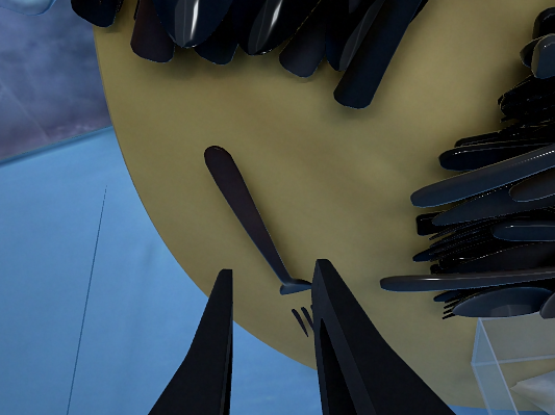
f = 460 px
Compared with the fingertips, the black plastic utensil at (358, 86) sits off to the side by 3.0 cm to the right.
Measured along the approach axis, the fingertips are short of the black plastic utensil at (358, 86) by 6.0 cm.
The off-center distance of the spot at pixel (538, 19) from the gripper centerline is 8.5 cm to the right.
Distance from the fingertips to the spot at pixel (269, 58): 7.7 cm.
